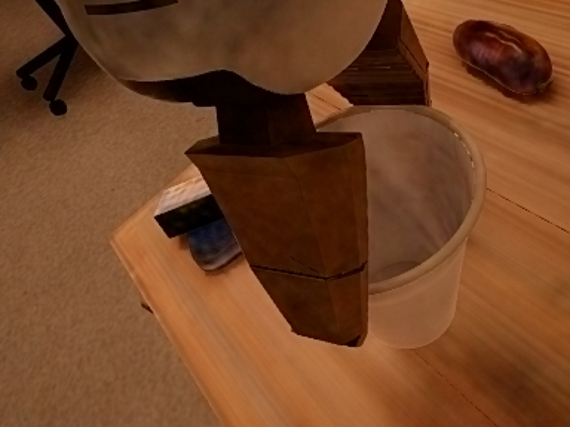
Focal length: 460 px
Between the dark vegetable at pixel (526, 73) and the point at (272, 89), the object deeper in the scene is the dark vegetable at pixel (526, 73).
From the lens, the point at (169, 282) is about 475 millimeters away.
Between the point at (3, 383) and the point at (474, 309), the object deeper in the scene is the point at (3, 383).
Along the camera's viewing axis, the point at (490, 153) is 413 millimeters out.
